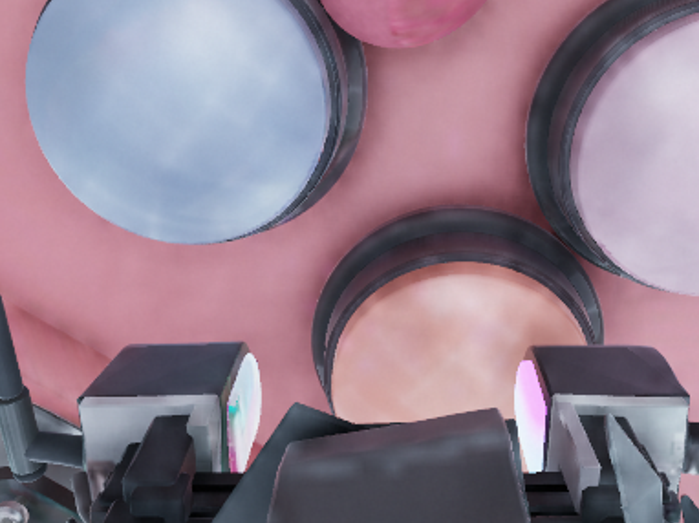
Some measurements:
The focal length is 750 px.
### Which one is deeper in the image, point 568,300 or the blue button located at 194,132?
point 568,300

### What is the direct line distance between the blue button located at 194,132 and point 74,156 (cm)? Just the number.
3.2

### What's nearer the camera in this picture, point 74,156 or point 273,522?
point 273,522

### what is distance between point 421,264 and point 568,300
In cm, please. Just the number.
4.1

